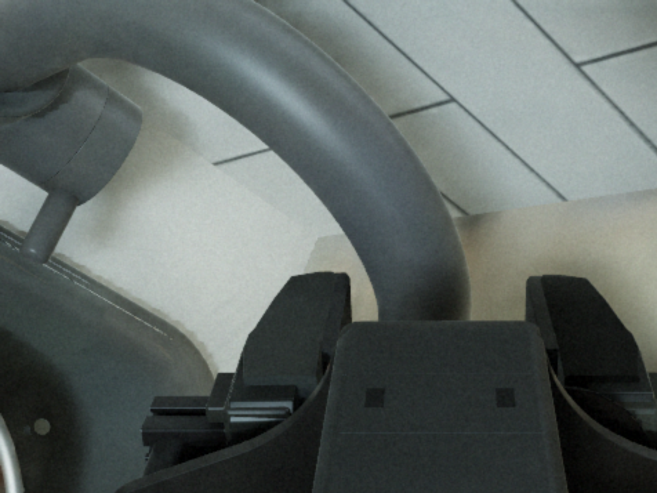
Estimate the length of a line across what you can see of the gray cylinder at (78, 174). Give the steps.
Real span ≈ 4.8 cm
Edge pixels: (22, 255), (132, 100)
Span in pixels = √((132 − 22)² + (255 − 100)²) = 190 px
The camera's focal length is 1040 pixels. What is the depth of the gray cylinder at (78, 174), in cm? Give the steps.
Distance = focal length × real span ÷ span in pixels = 1040 × 4.8 ÷ 190 = 26.3 cm
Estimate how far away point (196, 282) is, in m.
0.321
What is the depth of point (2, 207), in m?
0.282
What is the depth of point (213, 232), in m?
0.327
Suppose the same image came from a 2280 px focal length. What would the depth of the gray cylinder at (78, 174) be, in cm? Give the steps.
Distance = focal length × real span ÷ span in pixels = 2280 × 4.8 ÷ 190 = 57.6 cm
